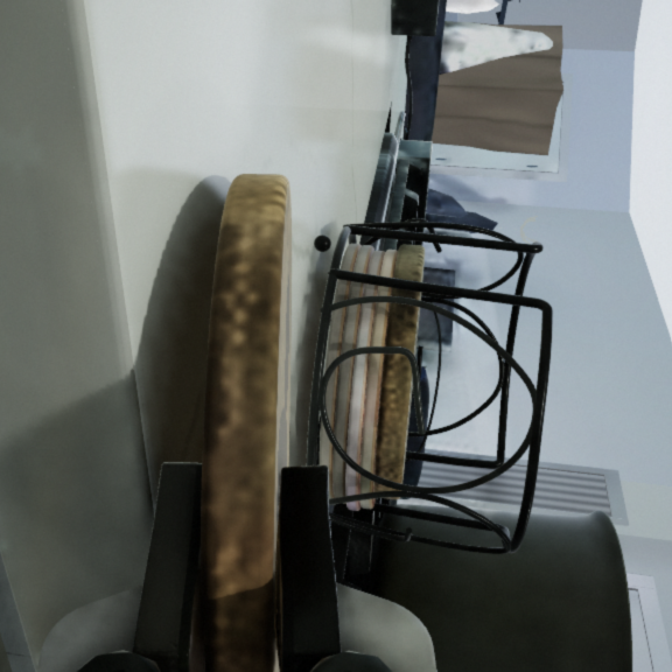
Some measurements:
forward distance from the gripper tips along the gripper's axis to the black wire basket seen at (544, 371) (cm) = 12.0
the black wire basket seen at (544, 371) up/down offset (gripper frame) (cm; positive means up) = -5.4
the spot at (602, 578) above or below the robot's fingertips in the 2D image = below
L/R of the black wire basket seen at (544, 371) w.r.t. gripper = right
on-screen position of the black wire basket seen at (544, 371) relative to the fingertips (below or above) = above
